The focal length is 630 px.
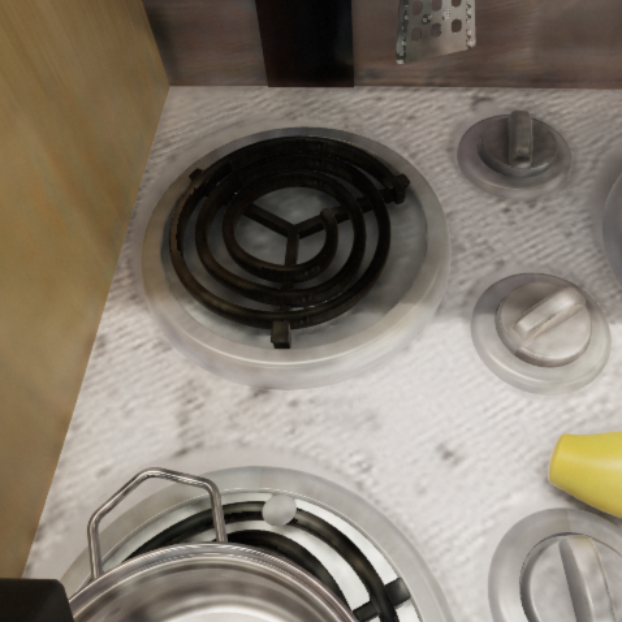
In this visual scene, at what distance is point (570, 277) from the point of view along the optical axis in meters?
0.260

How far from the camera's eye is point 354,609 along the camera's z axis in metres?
0.193

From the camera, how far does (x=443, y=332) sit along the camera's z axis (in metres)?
0.252

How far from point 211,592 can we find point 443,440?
0.305 ft

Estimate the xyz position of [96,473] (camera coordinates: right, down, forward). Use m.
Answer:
(-0.076, 0.058, 0.234)

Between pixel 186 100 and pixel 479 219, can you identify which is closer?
pixel 479 219

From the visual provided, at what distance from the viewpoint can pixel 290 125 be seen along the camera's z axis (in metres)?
0.320

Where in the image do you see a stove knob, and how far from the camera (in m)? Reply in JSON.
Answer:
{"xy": [595, 617], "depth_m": 0.179}

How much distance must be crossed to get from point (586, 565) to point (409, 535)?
0.056 metres

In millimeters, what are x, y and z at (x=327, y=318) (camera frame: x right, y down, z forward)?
(6, 3, 243)

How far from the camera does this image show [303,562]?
0.638 feet

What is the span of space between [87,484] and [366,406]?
0.338 ft

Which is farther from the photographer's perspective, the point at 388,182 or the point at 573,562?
the point at 388,182

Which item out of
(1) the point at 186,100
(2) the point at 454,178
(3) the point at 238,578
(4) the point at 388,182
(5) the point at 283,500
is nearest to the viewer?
(3) the point at 238,578

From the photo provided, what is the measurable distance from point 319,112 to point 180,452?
0.185 metres

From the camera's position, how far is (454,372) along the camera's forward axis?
24.2 cm

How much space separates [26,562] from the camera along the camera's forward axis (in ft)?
0.724

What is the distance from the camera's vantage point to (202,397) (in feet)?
0.807
